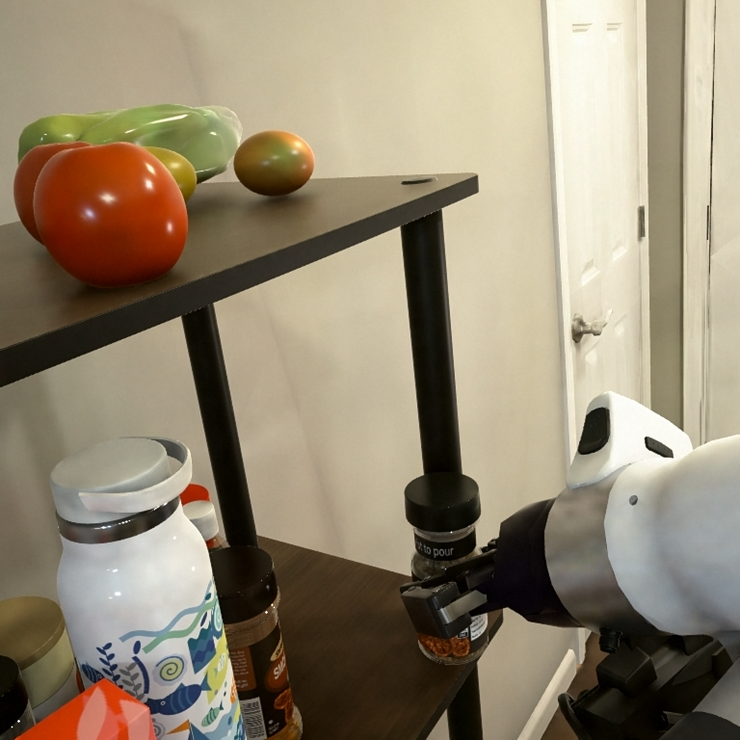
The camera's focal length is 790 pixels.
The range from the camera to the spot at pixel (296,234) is 394 millimeters.
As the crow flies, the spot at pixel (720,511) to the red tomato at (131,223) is 262 millimeters.
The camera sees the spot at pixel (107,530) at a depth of 374 millimeters.
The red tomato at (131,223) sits 300 millimeters from the camera.
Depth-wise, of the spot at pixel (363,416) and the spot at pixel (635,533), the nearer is the spot at pixel (635,533).
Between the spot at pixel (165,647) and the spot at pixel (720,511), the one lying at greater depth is the spot at pixel (165,647).
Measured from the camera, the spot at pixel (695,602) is 349 millimeters away.
